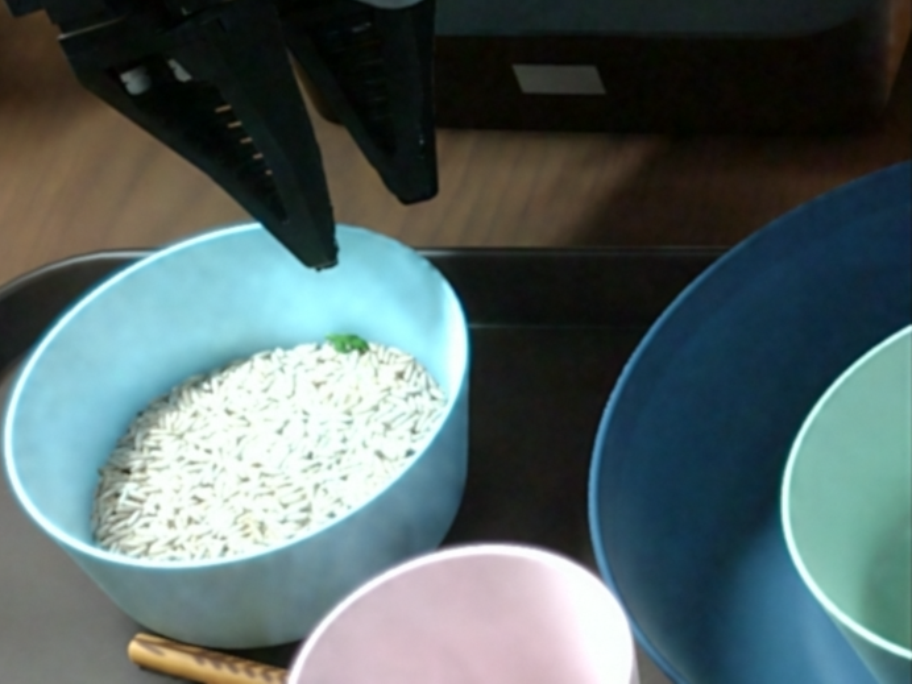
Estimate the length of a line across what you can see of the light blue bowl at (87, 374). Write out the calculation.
Actual size ≈ 11.9 cm
Edges: (68, 554), (454, 293)
Apparent size = √((454 − 68)² + (554 − 293)²) = 466 px
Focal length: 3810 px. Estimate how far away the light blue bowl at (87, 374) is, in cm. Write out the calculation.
Distance from the camera = focal length × actual size ÷ apparent size = 3810 × 11.9 ÷ 466 = 97.3 cm
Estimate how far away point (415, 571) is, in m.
0.832
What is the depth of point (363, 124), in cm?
97.5
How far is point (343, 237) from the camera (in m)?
0.980
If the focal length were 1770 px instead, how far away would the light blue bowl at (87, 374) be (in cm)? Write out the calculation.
Distance from the camera = focal length × actual size ÷ apparent size = 1770 × 11.9 ÷ 466 = 45.2 cm
